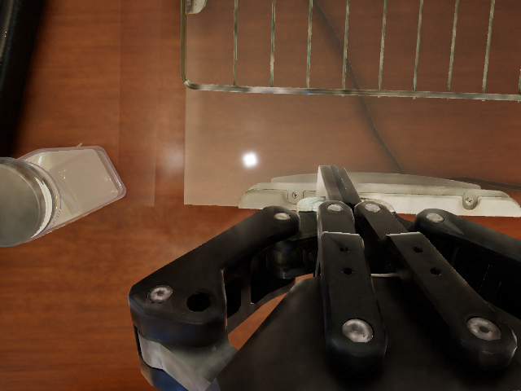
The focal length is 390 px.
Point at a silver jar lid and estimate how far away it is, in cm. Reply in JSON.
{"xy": [20, 196], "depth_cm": 18.3}
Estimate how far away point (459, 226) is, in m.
0.119
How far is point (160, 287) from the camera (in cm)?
9.1
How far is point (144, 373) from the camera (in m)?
0.098
